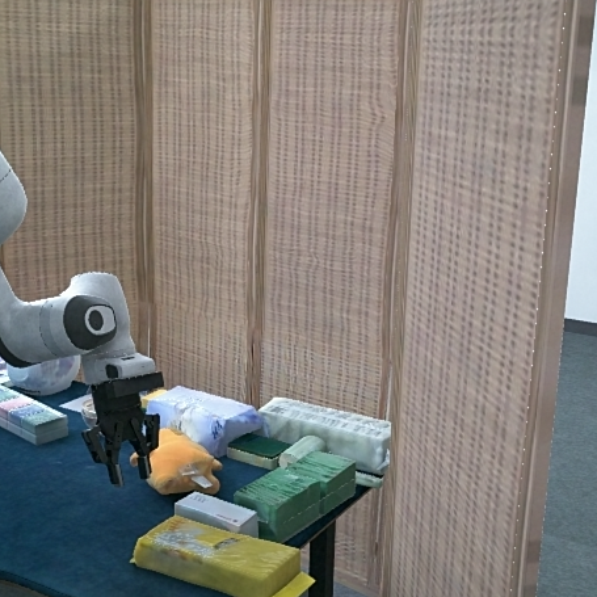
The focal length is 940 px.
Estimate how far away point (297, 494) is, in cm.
159.7
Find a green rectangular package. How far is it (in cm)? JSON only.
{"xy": [282, 537], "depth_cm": 157.2}
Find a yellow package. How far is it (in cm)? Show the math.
Position in the image: (246, 559)
Endpoints: (139, 538), (310, 585)
Apparent size = √((310 - 139)² + (585 - 538)²) = 177 px
Real size ≈ 27.8 cm
Distance = focal length · real size / apparent size = 940 · 27.8 / 177 = 147.6 cm
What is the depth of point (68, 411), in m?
2.10
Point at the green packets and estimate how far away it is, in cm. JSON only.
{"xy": [336, 471], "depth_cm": 170.2}
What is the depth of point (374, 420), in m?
1.93
